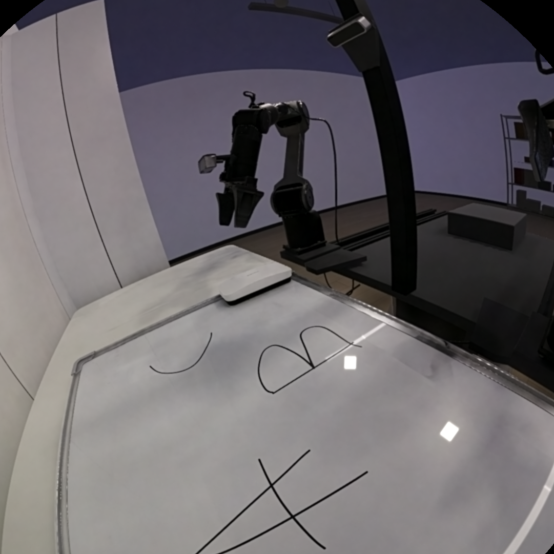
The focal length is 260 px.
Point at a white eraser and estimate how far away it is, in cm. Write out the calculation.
Location: (263, 279)
Opposite edges: (221, 296), (289, 267)
Size in pixels = √((289 - 221)² + (296 - 267)²) = 74 px
True size ≈ 13.1 cm
Depth = focal length × true size / size in pixels = 260 × 13.1 / 74 = 46.0 cm
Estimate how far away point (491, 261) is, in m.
0.43
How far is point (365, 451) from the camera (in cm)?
16.5
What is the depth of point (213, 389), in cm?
26.7
